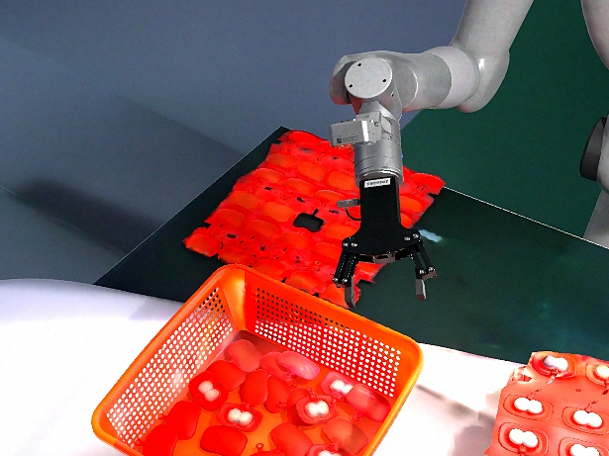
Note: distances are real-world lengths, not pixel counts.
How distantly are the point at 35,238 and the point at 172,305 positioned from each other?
147.9cm

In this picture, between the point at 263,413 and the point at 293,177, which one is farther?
the point at 293,177

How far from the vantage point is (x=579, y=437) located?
0.837m

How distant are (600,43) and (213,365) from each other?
0.668m

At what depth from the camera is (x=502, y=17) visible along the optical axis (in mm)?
1197

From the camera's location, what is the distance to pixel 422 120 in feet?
9.231

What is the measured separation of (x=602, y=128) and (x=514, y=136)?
1473 millimetres

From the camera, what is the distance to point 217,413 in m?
0.975

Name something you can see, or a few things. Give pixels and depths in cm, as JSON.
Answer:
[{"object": "orange basket", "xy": [242, 282], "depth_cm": 103.7}]

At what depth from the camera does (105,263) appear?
7.774 feet

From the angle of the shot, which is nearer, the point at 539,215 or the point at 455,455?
the point at 455,455

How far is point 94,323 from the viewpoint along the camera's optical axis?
1092 millimetres

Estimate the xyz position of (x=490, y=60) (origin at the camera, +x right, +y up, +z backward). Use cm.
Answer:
(27.9, 25.1, -124.3)

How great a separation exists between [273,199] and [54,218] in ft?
4.640

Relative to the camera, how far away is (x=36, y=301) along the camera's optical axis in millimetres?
1113

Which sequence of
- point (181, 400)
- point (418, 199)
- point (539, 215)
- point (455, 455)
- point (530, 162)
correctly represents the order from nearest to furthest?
point (455, 455) → point (181, 400) → point (418, 199) → point (539, 215) → point (530, 162)

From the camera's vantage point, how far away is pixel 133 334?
108.3 cm

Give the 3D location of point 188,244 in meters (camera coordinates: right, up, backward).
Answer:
(-0.173, -0.025, -1.246)
